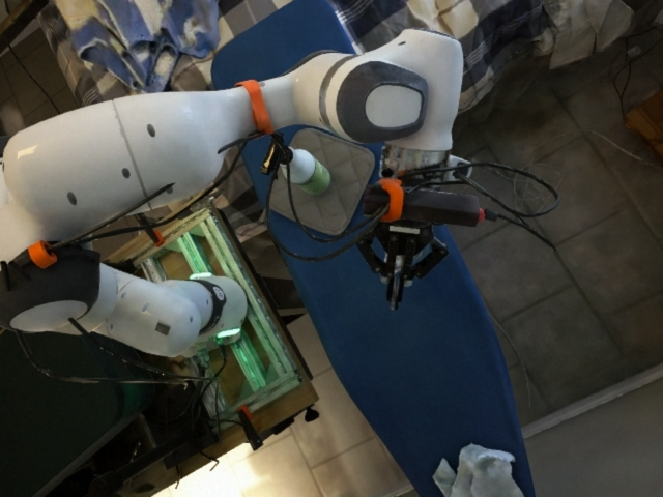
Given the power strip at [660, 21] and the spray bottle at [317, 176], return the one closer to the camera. The spray bottle
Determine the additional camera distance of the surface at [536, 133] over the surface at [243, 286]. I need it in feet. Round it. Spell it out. Two feet
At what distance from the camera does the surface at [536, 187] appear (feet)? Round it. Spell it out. Six feet
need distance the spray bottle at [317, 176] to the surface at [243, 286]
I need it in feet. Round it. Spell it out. One foot
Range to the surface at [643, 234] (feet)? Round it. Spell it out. Six feet
